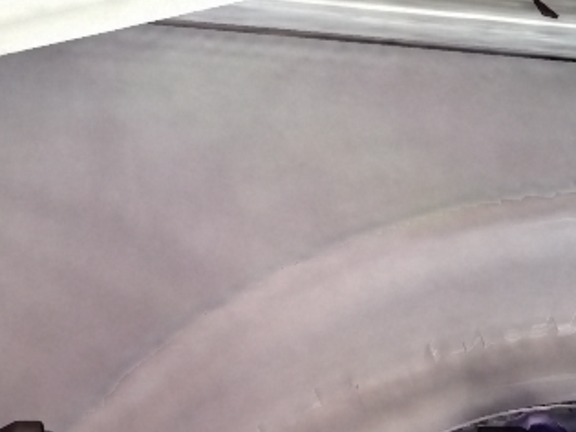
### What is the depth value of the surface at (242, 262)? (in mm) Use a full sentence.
The z-distance from the camera to the surface at (242, 262) is 205 millimetres.

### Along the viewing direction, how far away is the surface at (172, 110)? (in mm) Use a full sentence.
The distance between the camera and the surface at (172, 110) comes out to 225 millimetres.

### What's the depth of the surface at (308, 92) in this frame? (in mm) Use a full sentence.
Seen from the camera, the surface at (308, 92) lies at a depth of 234 millimetres.

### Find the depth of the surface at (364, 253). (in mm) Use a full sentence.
The camera is separated from the surface at (364, 253) by 210 millimetres.

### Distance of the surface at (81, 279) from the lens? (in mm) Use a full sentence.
In camera coordinates, the surface at (81, 279) has a depth of 198 millimetres.

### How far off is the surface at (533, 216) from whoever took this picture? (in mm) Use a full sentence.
The camera is separated from the surface at (533, 216) by 222 millimetres.

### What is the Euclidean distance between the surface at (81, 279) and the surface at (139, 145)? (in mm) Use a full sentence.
In the real scene, the surface at (81, 279) and the surface at (139, 145) are separated by 32 millimetres, point to point.

